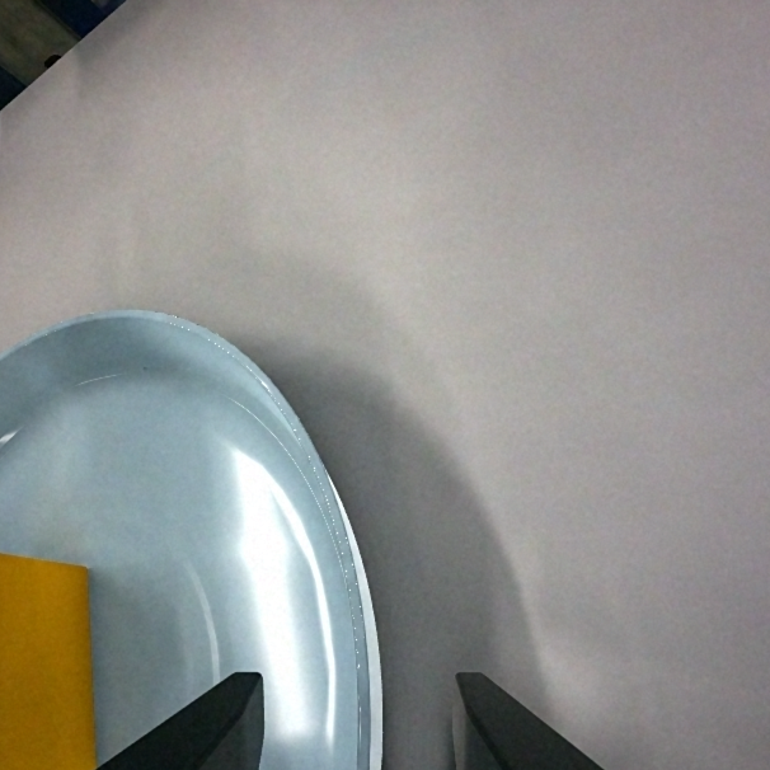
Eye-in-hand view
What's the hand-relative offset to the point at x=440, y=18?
Right by 1.9 centimeters, up by 13.3 centimeters, forward by 10.0 centimeters.
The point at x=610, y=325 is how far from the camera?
Around 12.9 centimeters.
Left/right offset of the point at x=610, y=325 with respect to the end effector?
Right by 4.6 centimeters.
